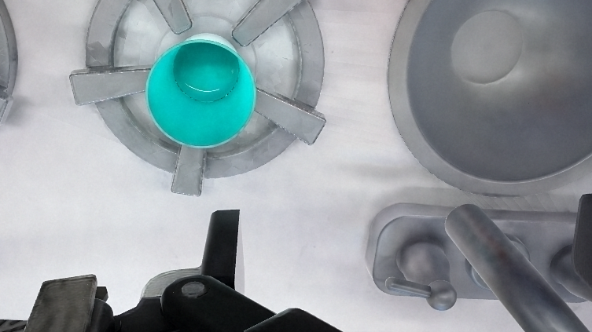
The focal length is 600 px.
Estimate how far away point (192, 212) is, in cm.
37.4
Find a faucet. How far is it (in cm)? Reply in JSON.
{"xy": [551, 318], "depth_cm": 22.7}
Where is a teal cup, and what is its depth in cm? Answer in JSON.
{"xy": [193, 96], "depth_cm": 32.9}
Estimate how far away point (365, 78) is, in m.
0.347
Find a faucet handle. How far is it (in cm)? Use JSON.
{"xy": [421, 268], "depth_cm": 34.8}
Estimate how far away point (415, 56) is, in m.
0.384
